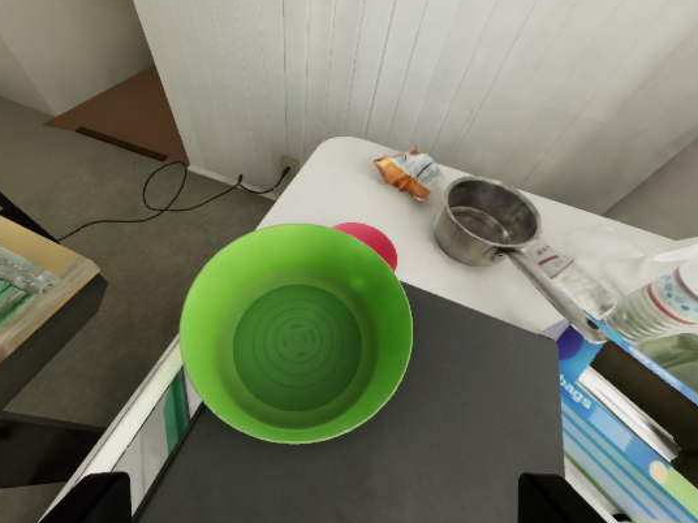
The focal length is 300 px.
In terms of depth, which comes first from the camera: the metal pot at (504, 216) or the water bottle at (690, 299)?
the water bottle
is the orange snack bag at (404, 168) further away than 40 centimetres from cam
yes
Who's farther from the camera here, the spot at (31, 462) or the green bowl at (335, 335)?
the spot at (31, 462)
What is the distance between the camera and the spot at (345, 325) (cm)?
20.3 centimetres
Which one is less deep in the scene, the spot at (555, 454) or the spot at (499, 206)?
the spot at (555, 454)
